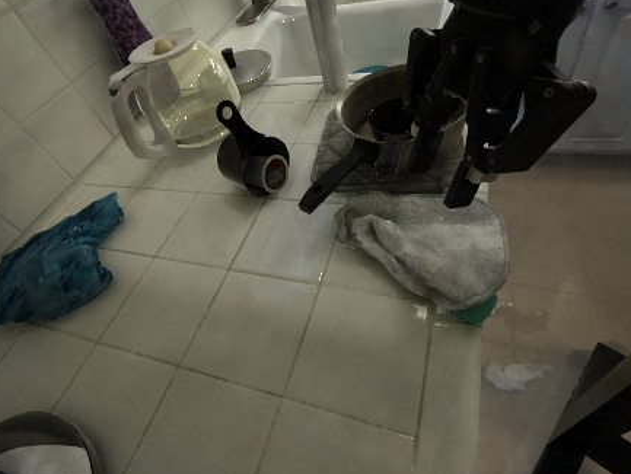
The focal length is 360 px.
The surface at 564,80 has a depth from the camera of 18.3 cm.
The camera is separated from the purple soap bottle at 112,10 by 55.8 cm.
Out of the tube at 325,38 and the blue cloth at 63,253, closest to the camera is the blue cloth.
The grey cloth at 427,239 and the purple soap bottle at 112,10 are 59.9 cm apart.
Looking through the camera, the grey cloth at 427,239 is about 34.9 cm away.
The vector from the glass coffee carafe at 162,72 to the tube at 325,38 has a length of 23.9 cm.
Measured in 3D, the distance from the black scoop at 244,142 to the blue cloth at 63,253 is 25.6 cm.
Seen from the camera, the black scoop at 244,142 lies at a depth of 40.9 cm.
